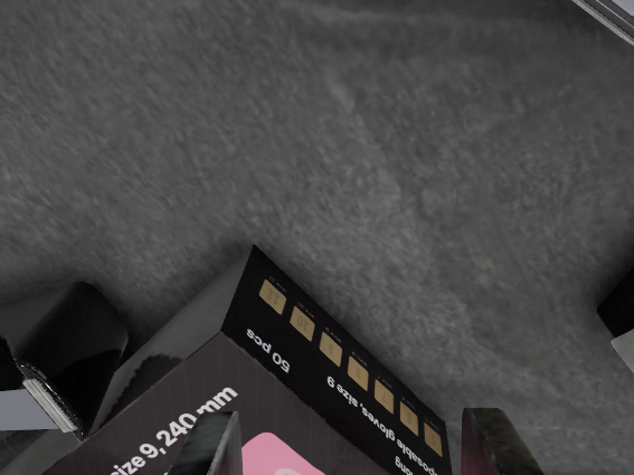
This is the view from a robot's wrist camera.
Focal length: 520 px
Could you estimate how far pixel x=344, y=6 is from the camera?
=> 175 mm
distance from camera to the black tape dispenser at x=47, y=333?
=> 197 mm
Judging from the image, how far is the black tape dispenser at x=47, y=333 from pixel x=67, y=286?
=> 43 mm
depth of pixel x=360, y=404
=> 208 mm
